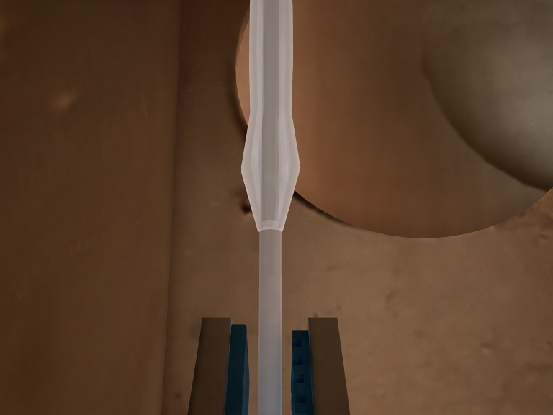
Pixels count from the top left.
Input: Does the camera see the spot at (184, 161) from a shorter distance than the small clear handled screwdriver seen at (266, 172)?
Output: No
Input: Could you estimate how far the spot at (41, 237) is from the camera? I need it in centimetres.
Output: 7.3 cm
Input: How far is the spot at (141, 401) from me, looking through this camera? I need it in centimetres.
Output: 12.3 cm
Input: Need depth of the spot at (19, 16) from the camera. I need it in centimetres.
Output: 6.8 cm
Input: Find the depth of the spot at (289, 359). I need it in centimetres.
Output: 14.6 cm
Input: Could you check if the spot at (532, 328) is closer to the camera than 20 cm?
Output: Yes
